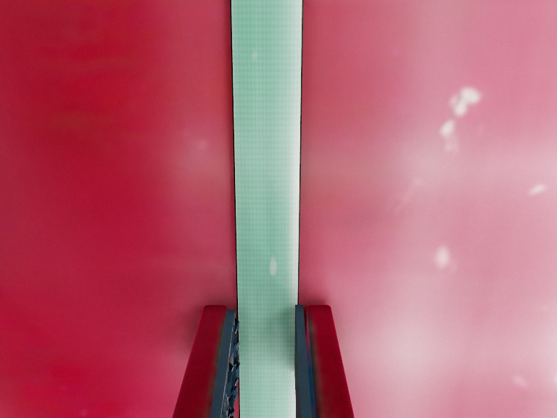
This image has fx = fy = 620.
### Need to know how much deeper point column 266, row 281 is than point column 325, row 371. Answer in inches. Use a full sentence.
Behind point column 325, row 371, at a greater camera distance, sits point column 266, row 281, by 1.0 inches.

### Along the viewing direction, how far away is point column 251, row 284 (inches)? Use a full sentence.
The distance between the lens and point column 251, row 284 is 6.1 inches.

### Would you say point column 202, row 390 or point column 262, row 234 is farther from the camera? Use a full sentence.
Of point column 202, row 390 and point column 262, row 234, the one with the larger depth is point column 262, row 234.

### Estimate, in the real 3D scene, the distance from point column 325, row 371 to point column 251, row 284. Answer in inches. Use a full sentence.
In the real scene, point column 325, row 371 and point column 251, row 284 are separated by 1.3 inches, point to point.

### What's the camera depth reading for point column 271, row 43 (inches)? Use a full sentence.
Point column 271, row 43 lies at roughly 5.4 inches from the camera.

### distance from point column 271, row 43 to point column 261, row 219 (inches)? Use a full sentence.
The 3D distance between point column 271, row 43 and point column 261, row 219 comes to 1.6 inches.

### What's the range from the camera to point column 261, row 219 (inches)? Use a full sentence.
The range from the camera to point column 261, row 219 is 5.9 inches.

